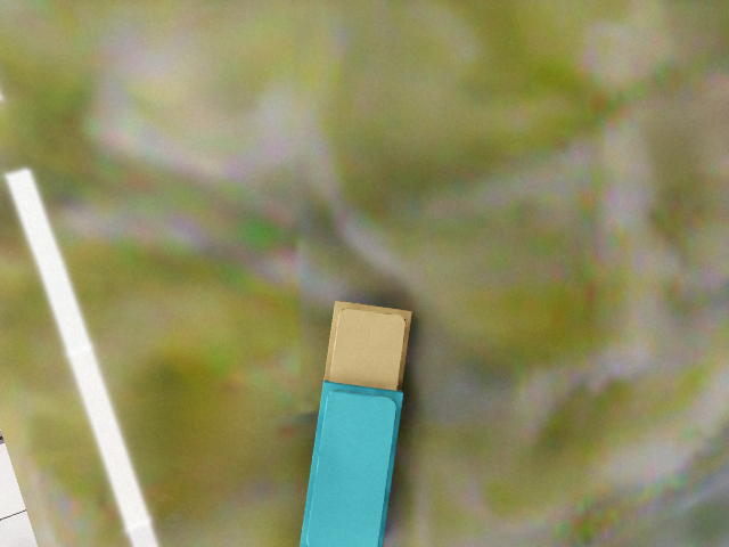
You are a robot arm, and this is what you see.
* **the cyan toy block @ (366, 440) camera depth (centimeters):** 9.9
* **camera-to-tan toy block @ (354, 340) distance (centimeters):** 10.3
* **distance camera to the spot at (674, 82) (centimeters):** 11.4
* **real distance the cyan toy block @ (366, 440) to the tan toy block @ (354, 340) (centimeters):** 1.9
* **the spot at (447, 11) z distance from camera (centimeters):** 11.3
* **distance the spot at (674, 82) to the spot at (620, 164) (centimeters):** 2.2
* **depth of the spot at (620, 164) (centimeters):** 11.3
